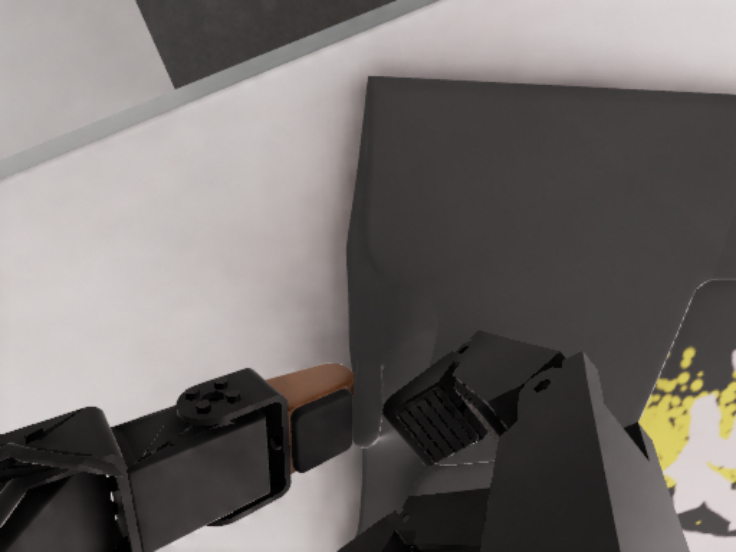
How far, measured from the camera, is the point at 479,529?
119mm

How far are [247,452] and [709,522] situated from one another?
0.881 feet

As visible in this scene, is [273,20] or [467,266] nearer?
[467,266]

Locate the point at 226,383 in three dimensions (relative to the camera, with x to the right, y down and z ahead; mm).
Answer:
(-41, 31, 134)

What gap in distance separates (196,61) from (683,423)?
18.59 inches

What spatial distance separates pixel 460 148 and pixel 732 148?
3.95 inches

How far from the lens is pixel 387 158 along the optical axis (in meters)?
0.14

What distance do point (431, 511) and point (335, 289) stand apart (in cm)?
8.4

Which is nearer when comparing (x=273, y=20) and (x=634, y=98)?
(x=634, y=98)

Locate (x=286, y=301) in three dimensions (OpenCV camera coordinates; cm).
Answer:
(-3.2, 1.0, 18.2)

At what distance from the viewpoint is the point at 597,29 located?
0.15 metres

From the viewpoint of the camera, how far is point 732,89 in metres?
0.16

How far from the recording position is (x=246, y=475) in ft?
0.43

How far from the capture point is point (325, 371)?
154 mm

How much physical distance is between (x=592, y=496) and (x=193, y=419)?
9.5 centimetres

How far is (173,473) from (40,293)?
0.332ft

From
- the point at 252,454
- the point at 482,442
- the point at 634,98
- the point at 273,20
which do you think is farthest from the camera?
the point at 273,20

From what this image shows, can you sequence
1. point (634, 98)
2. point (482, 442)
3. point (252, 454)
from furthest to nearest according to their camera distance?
1. point (482, 442)
2. point (634, 98)
3. point (252, 454)

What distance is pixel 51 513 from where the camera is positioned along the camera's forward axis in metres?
0.10

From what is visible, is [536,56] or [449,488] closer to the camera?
[536,56]

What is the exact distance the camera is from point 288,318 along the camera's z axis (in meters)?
0.19

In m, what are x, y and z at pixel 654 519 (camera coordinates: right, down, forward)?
(0.043, 0.037, 0.070)

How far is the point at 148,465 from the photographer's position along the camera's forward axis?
111 millimetres
